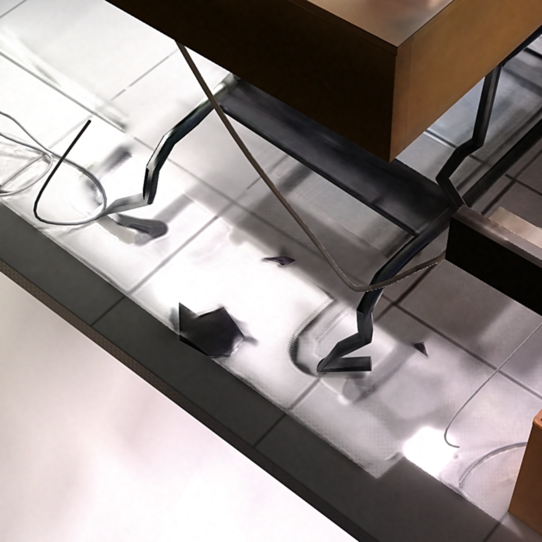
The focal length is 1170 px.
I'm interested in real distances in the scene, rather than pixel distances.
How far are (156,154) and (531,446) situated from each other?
88.6cm

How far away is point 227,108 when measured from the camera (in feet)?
7.232

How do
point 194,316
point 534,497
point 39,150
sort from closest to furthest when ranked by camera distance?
point 534,497, point 194,316, point 39,150

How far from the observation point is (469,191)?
2052 millimetres

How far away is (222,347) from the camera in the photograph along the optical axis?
2.125 meters

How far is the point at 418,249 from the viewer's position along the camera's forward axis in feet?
6.533

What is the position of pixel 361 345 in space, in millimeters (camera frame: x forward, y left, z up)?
(2016, -155, -128)

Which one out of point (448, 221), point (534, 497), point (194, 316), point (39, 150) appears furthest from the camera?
point (39, 150)

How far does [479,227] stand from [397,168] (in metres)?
0.670

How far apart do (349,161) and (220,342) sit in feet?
1.316

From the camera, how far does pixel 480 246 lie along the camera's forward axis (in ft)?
4.766

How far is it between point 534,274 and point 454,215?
0.123 m

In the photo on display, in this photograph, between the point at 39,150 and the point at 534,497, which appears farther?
the point at 39,150

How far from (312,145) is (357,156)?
86 millimetres

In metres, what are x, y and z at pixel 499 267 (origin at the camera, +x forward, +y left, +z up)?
(1.454, -0.283, 0.004)

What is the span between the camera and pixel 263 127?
2171 mm

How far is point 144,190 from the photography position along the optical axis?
2224mm

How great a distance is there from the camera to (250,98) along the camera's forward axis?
222.0cm

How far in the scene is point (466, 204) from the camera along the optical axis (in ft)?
6.685

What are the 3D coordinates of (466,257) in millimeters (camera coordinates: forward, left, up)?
(1487, -247, 17)

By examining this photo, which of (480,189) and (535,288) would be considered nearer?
(535,288)

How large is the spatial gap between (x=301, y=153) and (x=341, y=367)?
394 millimetres

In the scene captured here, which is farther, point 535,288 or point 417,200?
point 417,200
